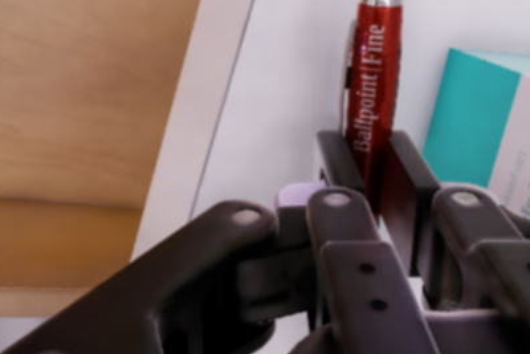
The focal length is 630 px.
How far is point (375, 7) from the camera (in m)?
0.14
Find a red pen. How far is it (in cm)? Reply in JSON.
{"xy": [378, 68], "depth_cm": 14.9}
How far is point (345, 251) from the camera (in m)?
0.10
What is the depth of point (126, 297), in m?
0.09
